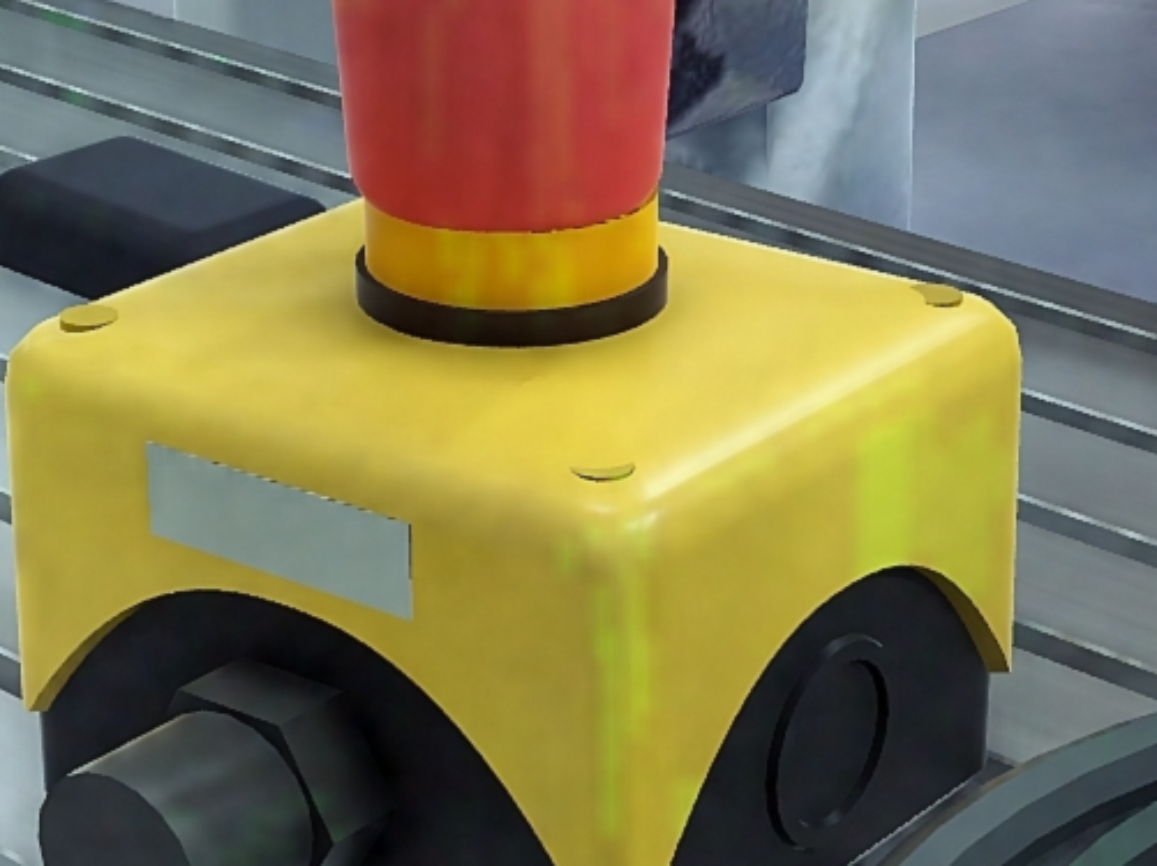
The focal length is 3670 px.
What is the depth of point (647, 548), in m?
0.325
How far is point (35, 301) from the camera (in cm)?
53.7
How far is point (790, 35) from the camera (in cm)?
224.1
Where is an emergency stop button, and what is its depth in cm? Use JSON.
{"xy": [513, 529], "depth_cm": 32.9}
